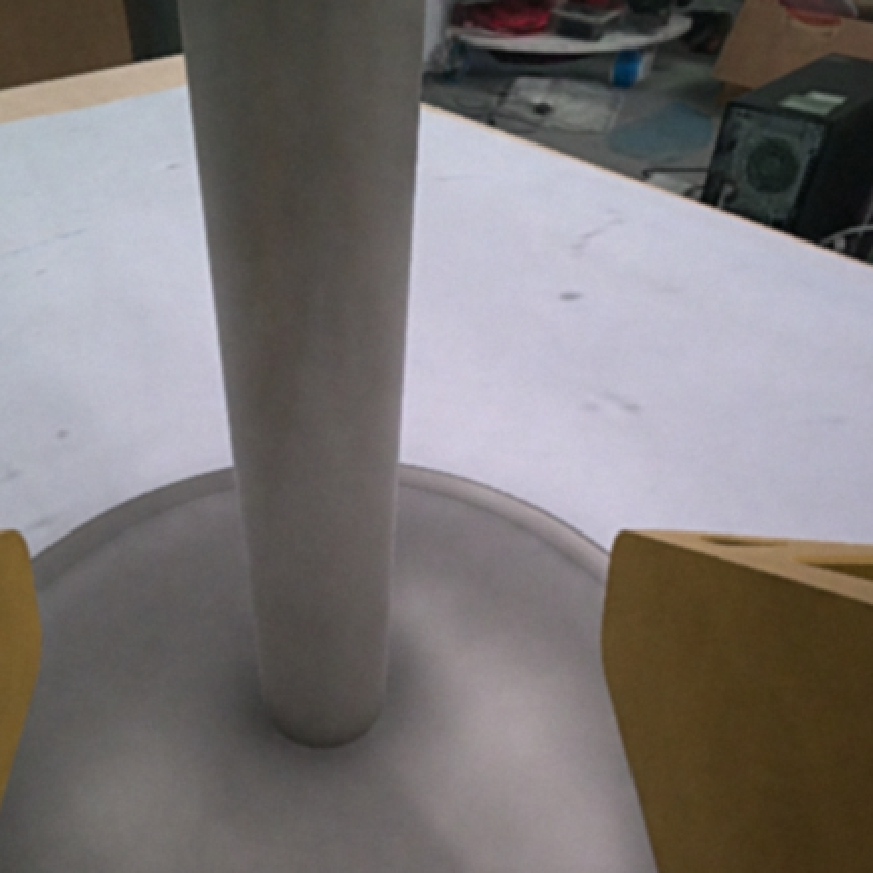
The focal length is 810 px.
> The point at (51, 799) is on the left or the right of the end effector?
Left
> How far above or below the gripper's pointing line is the point at (192, 821) in the wrist camera image?
4.9 cm down
> Can you tell how far the point at (192, 821) is from the camera?
11.1 cm
> How far left or right should I steer the arm to line up with the point at (192, 821)?
1.8 cm to the left
> Along the line the hand is pointing, how far ahead of the fingertips does the point at (51, 799) lie?
2.3 cm
